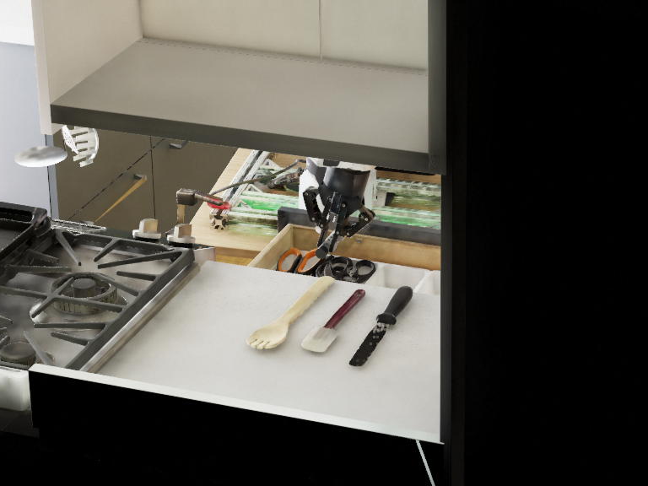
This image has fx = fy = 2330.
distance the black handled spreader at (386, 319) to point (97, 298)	0.51m
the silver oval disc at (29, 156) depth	3.59m
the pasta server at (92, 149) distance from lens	3.71m
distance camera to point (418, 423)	3.62m
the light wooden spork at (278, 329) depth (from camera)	3.91m
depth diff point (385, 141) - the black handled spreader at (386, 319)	-0.69m
